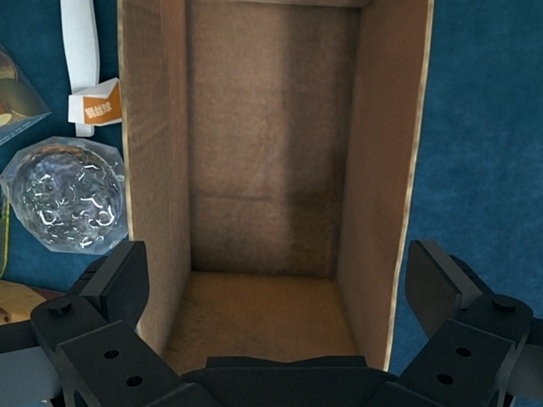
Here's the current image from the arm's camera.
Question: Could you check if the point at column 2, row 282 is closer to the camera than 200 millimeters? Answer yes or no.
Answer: No.

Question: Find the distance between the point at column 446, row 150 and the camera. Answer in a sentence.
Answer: The point at column 446, row 150 has a depth from the camera of 366 millimeters.

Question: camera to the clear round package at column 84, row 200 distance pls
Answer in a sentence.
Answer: Relative to the camera, the clear round package at column 84, row 200 sits at a depth of 327 millimeters.

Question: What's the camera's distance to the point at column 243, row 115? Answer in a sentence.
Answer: The point at column 243, row 115 appears at a camera distance of 353 millimeters.

